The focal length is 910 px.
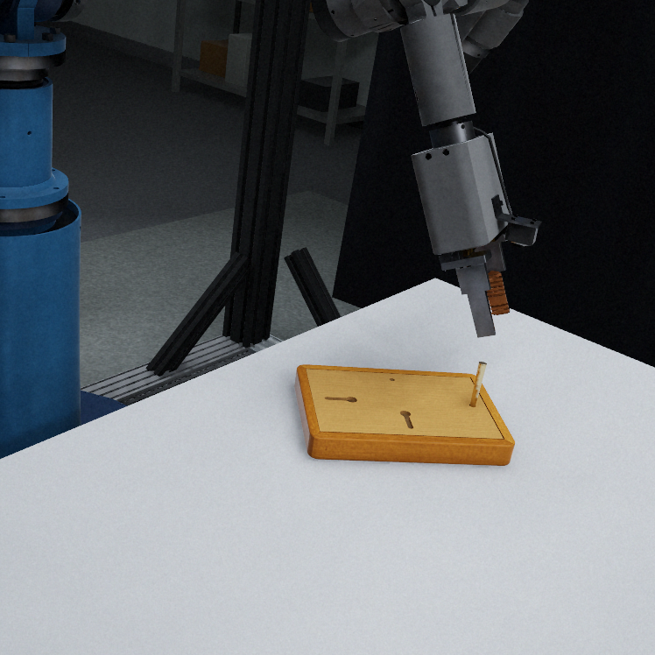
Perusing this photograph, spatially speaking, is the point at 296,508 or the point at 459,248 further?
the point at 459,248

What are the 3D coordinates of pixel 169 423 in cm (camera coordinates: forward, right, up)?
(74.6, -12.9, -7.8)

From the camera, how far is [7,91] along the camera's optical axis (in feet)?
2.799

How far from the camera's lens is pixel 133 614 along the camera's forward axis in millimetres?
555

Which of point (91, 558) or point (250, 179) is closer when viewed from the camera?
point (91, 558)

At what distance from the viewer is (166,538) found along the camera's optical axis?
2.031 ft

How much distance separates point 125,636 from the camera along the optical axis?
1.767ft

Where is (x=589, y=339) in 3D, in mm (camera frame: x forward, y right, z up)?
(2042, 593, -26)

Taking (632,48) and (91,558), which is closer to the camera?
(91,558)

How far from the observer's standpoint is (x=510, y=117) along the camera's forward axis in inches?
79.58

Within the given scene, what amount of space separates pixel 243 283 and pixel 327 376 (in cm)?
126.6

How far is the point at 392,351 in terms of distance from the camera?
917 millimetres

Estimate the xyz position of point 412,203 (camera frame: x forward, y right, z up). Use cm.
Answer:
(225.7, 21.2, 31.1)

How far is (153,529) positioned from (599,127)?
1569mm

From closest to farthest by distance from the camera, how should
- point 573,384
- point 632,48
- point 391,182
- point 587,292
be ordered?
1. point 573,384
2. point 632,48
3. point 587,292
4. point 391,182

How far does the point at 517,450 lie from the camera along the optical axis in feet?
2.559

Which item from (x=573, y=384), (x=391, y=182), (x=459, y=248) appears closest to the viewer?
(x=459, y=248)

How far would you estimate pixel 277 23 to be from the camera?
1811 millimetres

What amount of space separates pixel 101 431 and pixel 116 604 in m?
0.191

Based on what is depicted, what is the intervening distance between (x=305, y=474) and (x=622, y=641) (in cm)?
25.5

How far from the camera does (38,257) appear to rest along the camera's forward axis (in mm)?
913

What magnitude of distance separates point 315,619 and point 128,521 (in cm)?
15.0

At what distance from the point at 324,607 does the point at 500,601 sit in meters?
0.120
